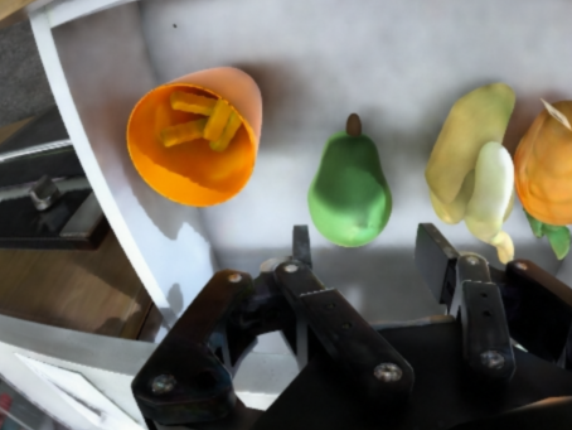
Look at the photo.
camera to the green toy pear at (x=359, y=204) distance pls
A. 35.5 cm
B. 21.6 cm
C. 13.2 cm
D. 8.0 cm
B
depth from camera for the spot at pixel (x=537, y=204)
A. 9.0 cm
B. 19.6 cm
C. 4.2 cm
B
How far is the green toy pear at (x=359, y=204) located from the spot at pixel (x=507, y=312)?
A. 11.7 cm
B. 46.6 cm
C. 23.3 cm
A
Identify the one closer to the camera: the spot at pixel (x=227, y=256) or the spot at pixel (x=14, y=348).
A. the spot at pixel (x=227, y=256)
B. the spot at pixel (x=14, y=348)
B
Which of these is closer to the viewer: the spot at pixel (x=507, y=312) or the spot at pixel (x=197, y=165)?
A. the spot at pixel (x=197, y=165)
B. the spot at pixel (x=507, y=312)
B
